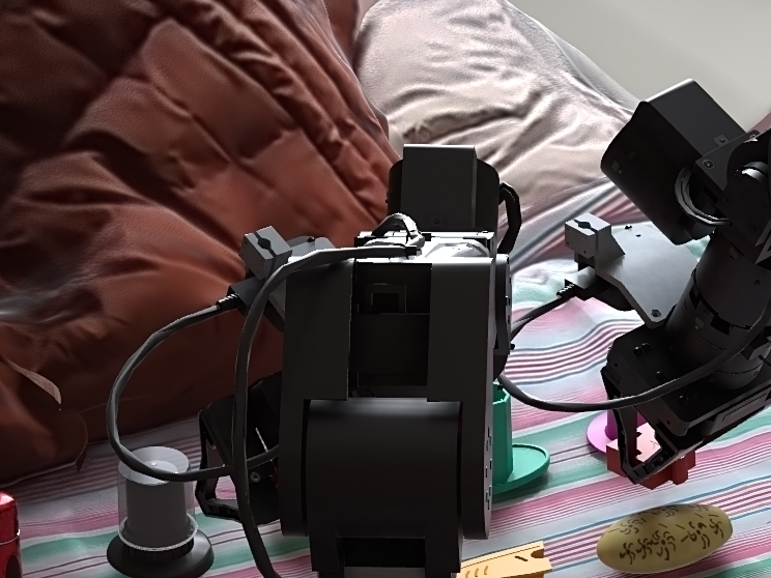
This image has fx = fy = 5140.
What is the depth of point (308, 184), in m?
3.11
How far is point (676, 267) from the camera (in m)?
2.85
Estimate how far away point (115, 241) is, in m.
3.05
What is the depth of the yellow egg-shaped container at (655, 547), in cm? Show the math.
Physical size ≈ 8.0 cm
Edges: (597, 555), (730, 521)
Size in pixels = √((730 - 597)² + (555 - 521)²) = 137 px
Depth = focal length · physical size / size in pixels = 5140 · 8.0 / 137 = 300.1 cm
